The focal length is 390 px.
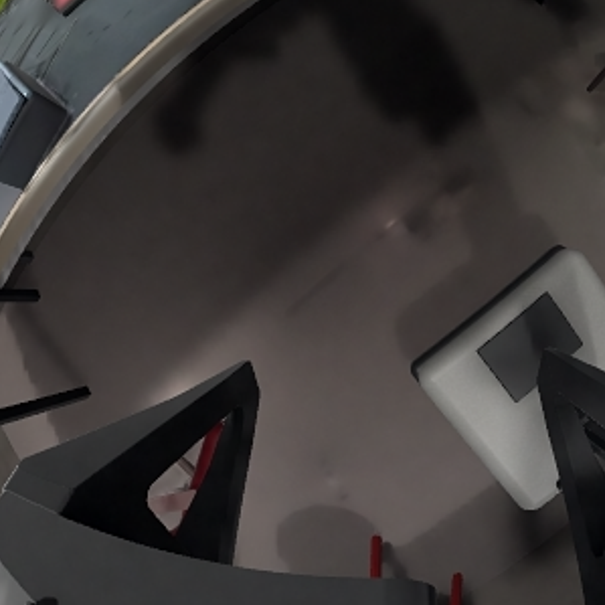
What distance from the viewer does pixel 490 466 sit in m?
0.729

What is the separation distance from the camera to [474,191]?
90.0 centimetres

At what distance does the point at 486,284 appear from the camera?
0.897 m

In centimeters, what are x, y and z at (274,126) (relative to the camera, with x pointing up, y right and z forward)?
(50.1, -9.8, 103.3)

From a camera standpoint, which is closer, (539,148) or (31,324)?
(539,148)

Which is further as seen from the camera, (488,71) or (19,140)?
(488,71)

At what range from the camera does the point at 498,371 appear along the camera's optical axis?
0.704 metres

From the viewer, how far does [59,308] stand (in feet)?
4.082

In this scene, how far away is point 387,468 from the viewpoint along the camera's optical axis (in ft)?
3.173

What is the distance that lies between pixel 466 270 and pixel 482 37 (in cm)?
73.5

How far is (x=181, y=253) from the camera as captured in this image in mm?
1105

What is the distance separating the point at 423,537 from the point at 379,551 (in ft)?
0.471

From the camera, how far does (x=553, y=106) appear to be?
32.73 inches

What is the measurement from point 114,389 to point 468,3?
1.706 metres

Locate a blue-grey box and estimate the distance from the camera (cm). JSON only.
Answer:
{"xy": [27, 128], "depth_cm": 27.0}

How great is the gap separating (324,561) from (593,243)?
4.052 ft

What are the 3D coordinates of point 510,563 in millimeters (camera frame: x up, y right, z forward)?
(-832, 590, 877)

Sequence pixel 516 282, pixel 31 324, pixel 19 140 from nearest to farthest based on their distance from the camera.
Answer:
pixel 19 140 < pixel 516 282 < pixel 31 324
